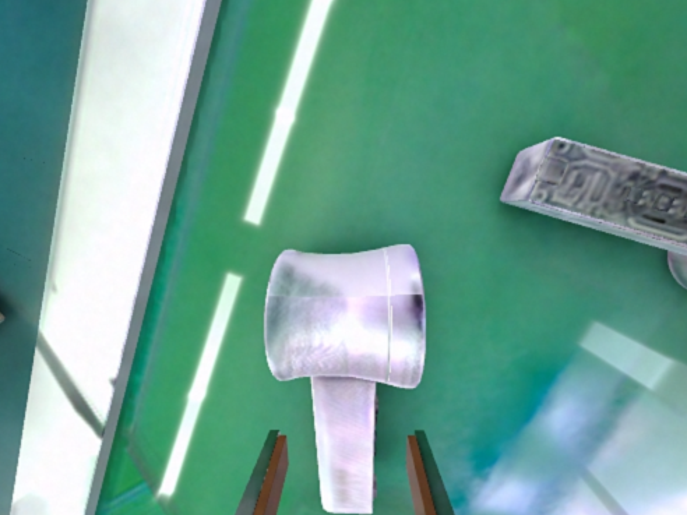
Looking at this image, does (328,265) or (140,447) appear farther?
(140,447)

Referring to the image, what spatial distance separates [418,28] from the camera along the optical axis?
11.5cm

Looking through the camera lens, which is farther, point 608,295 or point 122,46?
point 608,295

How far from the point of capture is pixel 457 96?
0.395 ft

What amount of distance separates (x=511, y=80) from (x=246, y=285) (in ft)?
0.531

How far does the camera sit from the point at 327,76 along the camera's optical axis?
0.395ft

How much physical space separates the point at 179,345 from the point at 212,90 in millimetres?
133

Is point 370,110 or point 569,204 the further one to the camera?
point 370,110

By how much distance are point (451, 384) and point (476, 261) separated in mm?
75

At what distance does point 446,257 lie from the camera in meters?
0.137

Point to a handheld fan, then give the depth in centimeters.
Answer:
[324, 337], 8.9 centimeters

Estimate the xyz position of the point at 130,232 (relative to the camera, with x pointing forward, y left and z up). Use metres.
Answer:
(0.128, 0.099, 0.012)

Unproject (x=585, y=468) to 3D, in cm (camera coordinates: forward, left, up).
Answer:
(16.5, -15.9, -13.8)

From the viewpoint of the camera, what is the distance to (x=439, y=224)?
133 millimetres

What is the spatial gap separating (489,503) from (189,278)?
0.787 feet

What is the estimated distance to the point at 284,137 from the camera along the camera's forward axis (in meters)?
0.127

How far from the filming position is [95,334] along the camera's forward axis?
14.0 centimetres

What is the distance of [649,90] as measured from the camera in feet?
0.385
